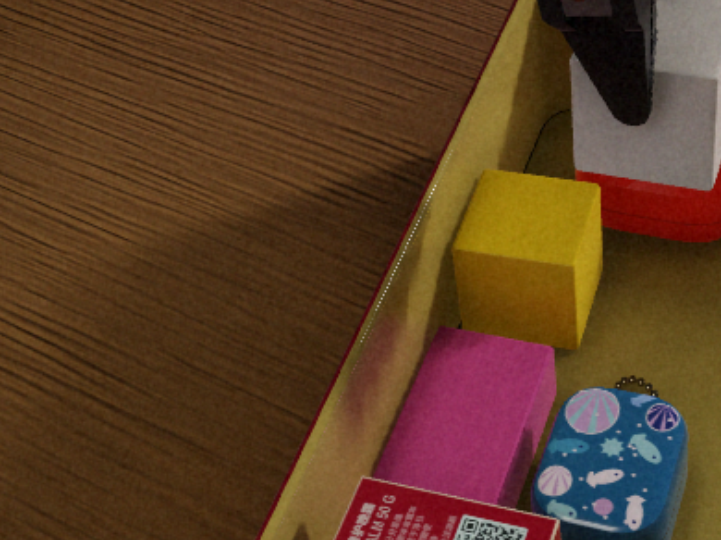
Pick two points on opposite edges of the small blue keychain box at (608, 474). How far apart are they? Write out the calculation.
True span: about 3.4 cm
Endpoints: (541, 457), (683, 493)
Apparent span = sqrt((683 - 541)^2 + (493 - 457)^2) = 146 px
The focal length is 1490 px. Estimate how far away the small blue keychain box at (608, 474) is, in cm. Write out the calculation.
Depth = focal length * true span / apparent span = 1490 * 3.4 / 146 = 34.7 cm
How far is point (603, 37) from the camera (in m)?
0.292
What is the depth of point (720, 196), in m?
0.392
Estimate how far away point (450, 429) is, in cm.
34.5
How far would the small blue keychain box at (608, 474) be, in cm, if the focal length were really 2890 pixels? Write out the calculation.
Depth = focal length * true span / apparent span = 2890 * 3.4 / 146 = 67.3 cm
